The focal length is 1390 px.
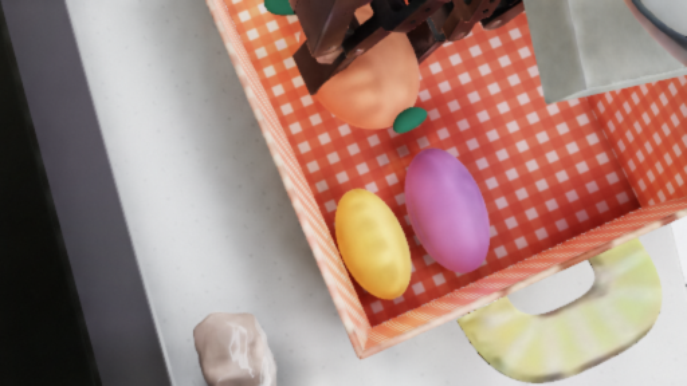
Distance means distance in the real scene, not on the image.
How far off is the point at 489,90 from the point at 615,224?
0.321 feet

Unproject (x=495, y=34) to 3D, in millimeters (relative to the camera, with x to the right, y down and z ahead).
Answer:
(75, -79, 688)

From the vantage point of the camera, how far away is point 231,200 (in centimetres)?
67.3

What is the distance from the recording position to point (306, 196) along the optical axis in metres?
0.619

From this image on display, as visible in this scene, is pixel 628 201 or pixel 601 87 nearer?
pixel 601 87

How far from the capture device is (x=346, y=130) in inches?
26.64

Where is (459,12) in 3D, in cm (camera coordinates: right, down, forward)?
(5.0, -7.7, 59.5)

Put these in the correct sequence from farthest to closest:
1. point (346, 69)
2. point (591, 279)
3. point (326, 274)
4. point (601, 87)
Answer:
point (591, 279), point (346, 69), point (326, 274), point (601, 87)

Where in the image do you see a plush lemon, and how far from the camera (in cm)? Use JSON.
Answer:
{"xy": [373, 224], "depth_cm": 61.3}

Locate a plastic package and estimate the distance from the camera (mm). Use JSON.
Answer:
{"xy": [223, 337], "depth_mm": 555}

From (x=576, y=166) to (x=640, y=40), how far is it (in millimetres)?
215

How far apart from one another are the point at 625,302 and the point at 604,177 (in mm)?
132

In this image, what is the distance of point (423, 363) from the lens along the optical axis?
0.649 m

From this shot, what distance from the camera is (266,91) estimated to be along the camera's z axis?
0.683 metres

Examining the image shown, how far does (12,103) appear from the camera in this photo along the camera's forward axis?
573 millimetres

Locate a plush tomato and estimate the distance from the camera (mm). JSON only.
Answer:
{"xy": [381, 70], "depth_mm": 605}

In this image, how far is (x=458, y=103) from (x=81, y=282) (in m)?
0.200

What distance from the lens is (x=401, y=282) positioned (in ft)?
2.038

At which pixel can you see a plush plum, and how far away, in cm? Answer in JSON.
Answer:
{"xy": [438, 201], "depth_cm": 61.7}

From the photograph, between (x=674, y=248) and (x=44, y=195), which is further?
(x=674, y=248)

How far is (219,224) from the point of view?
670 millimetres
